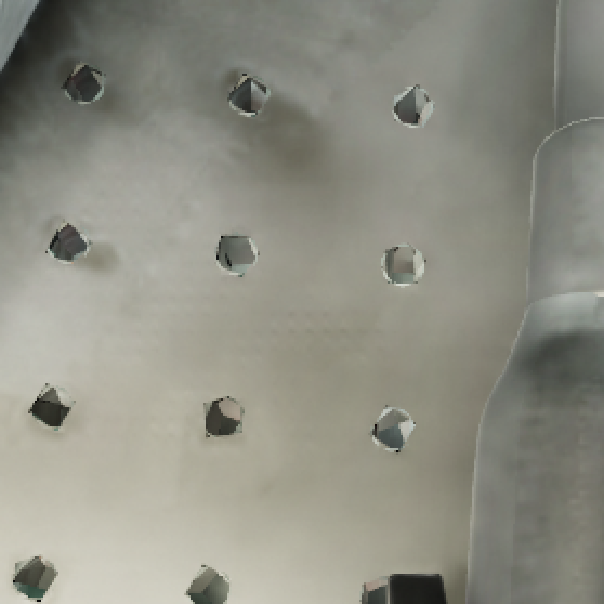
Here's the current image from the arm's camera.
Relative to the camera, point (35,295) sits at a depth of 7.8 inches.
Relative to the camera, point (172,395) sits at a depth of 7.6 inches.
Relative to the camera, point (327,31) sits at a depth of 8.2 inches.
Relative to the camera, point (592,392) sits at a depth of 5.8 inches.
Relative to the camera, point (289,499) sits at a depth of 7.4 inches.
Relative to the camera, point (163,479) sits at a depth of 7.5 inches.
